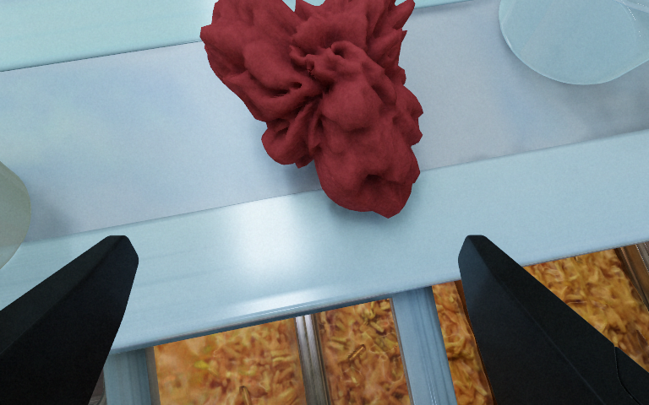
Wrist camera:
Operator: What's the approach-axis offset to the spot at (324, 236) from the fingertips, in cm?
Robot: 8.5
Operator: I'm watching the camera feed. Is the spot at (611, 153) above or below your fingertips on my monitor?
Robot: above
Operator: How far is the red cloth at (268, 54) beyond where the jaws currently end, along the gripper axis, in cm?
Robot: 9.8
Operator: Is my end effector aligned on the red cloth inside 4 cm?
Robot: yes
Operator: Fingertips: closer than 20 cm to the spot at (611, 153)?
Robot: no
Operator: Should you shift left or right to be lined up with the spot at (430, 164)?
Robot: right
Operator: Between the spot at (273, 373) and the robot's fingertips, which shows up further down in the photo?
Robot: the spot at (273, 373)
